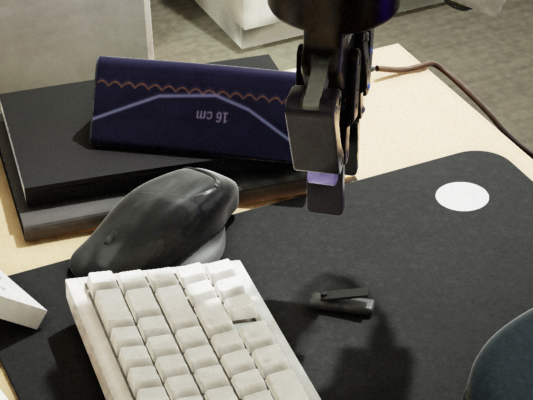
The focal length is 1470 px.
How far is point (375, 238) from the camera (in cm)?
100.5
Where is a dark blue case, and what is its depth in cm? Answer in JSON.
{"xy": [248, 104], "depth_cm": 103.5}
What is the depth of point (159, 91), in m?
1.045
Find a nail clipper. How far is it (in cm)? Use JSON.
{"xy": [351, 298], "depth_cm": 93.8}
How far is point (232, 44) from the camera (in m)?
2.875
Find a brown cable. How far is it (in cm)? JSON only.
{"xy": [480, 102], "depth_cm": 119.3}
